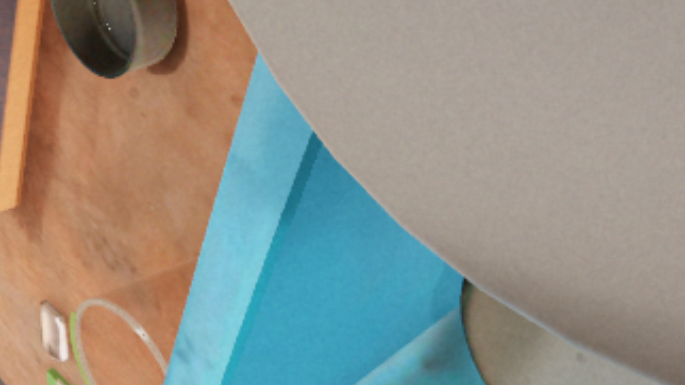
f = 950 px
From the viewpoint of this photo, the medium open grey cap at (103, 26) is 65.8 centimeters away.
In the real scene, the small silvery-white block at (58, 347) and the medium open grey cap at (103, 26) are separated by 39.5 centimeters, point to point.
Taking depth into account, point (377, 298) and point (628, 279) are 23.1 centimeters apart.
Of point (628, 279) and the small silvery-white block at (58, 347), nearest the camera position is point (628, 279).
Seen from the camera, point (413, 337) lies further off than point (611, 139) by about 32.1 centimeters.
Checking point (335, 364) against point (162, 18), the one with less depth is point (335, 364).
